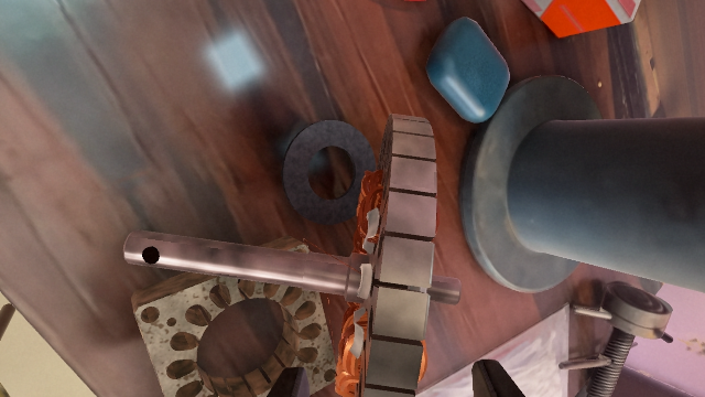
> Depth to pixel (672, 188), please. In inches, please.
7.5
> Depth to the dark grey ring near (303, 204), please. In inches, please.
8.0
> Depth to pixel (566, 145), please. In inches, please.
9.5
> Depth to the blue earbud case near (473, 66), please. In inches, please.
8.8
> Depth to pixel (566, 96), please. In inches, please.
11.3
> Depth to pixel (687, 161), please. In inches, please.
7.4
